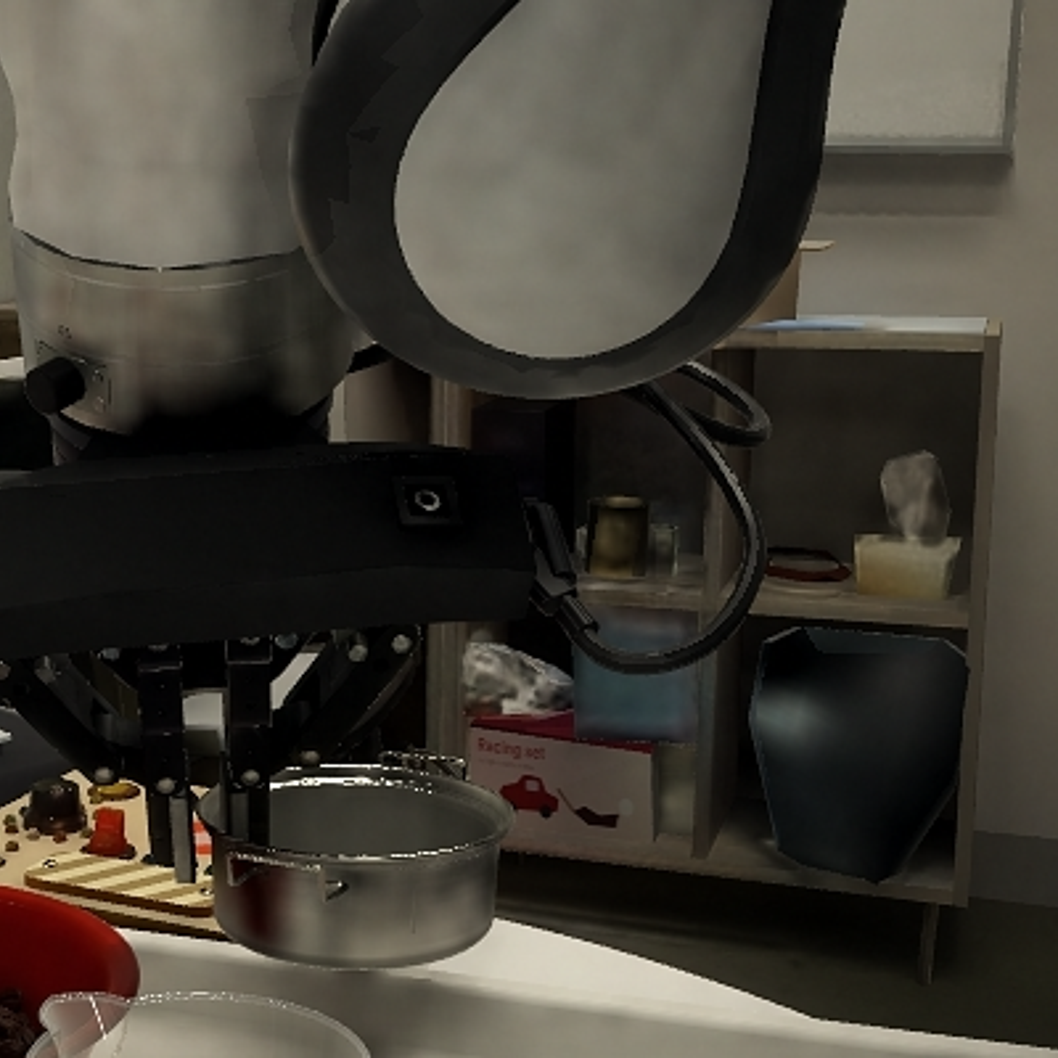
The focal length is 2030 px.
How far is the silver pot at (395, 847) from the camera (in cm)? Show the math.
True size ≈ 8.9 cm
Opposite edges: (212, 890), (499, 842)
Size in the image = sqrt((499 - 212)^2 + (890 - 842)^2) = 291 px
Distance from the camera = focal length * true size / size in the image = 2030 * 8.9 / 291 = 62.1 cm
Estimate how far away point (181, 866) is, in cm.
62.3
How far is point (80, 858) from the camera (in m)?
0.790
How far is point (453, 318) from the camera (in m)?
0.386
